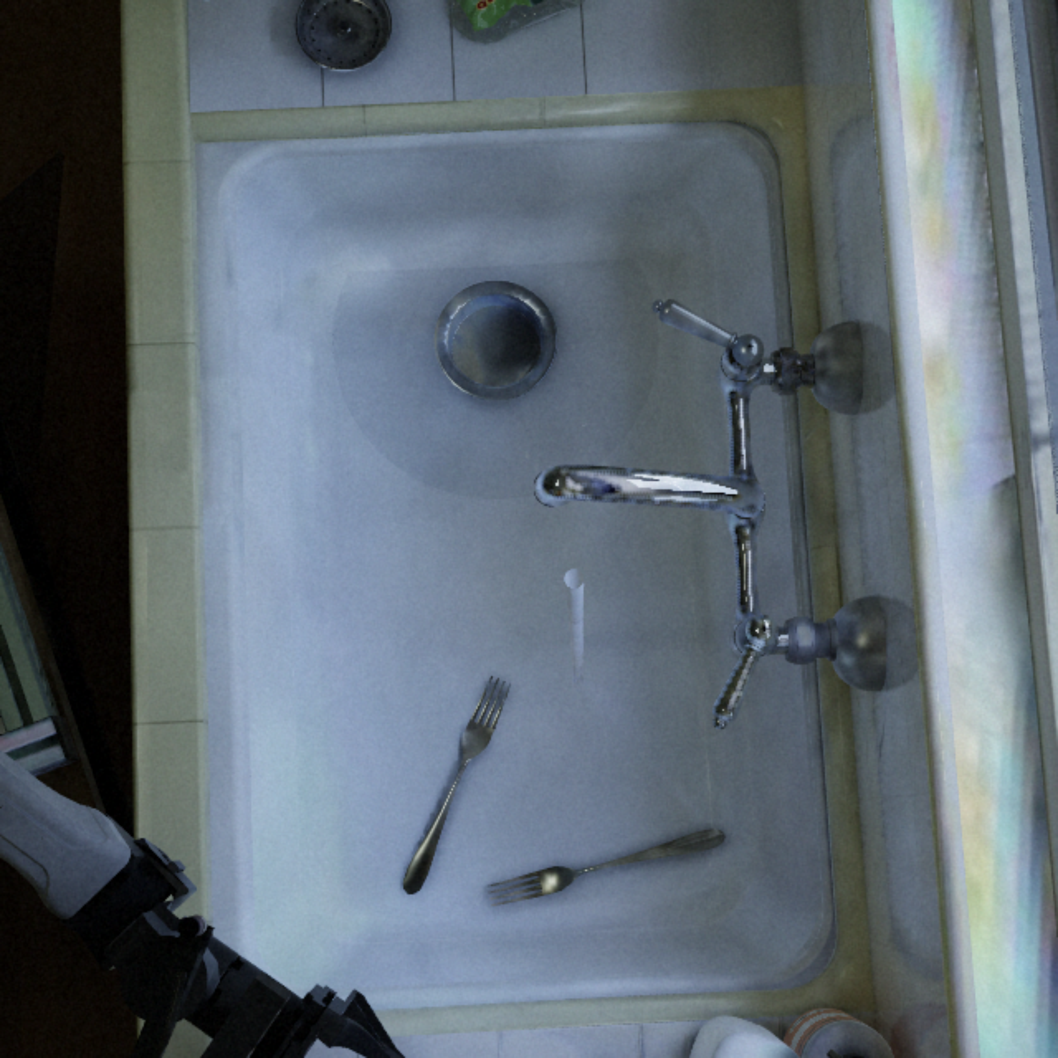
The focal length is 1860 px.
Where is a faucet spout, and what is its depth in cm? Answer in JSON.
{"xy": [738, 495], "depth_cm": 132.8}
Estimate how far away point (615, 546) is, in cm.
167.2
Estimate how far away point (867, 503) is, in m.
1.37
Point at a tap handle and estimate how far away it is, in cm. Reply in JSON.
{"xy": [675, 314], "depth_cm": 132.7}
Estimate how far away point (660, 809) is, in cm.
163.1
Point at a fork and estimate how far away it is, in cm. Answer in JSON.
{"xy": [552, 881], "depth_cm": 161.4}
